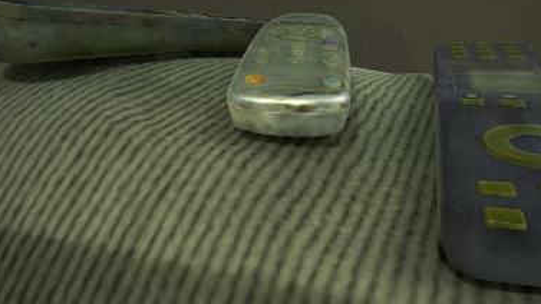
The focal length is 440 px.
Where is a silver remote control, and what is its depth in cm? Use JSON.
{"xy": [312, 52], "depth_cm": 19.2}
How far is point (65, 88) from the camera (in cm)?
18.9
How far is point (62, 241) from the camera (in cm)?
13.7
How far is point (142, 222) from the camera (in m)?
0.134
